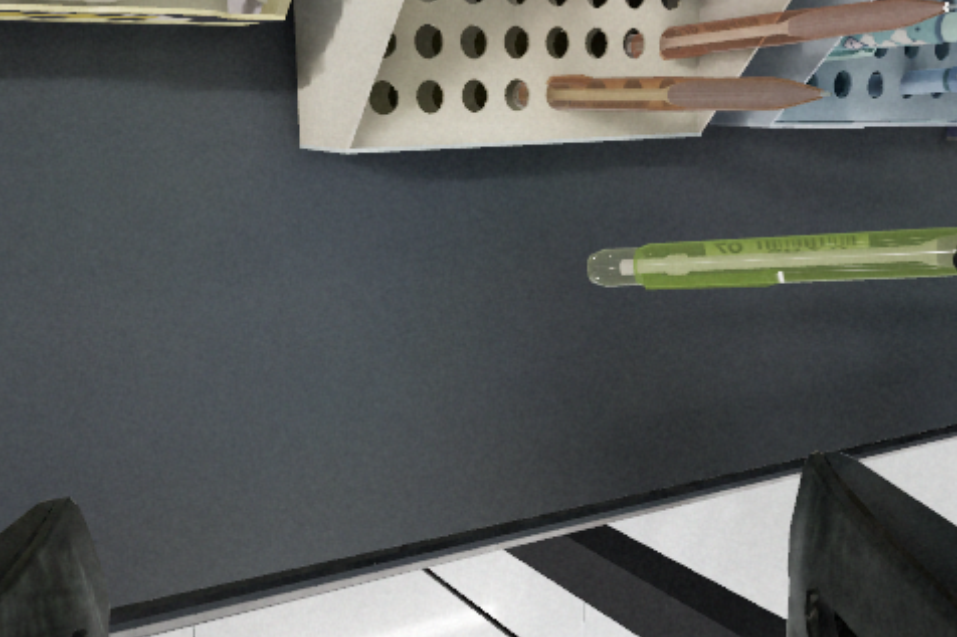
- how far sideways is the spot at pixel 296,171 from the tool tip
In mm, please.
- 41 millimetres to the left
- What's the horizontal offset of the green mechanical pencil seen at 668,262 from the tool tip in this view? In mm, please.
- 63 millimetres to the right
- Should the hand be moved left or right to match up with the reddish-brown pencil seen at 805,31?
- right
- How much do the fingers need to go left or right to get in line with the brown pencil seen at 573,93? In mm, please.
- 56 millimetres to the right
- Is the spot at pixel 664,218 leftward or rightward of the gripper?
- right
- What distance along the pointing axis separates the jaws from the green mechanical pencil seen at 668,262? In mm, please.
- roughly 157 millimetres
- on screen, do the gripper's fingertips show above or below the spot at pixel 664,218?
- below
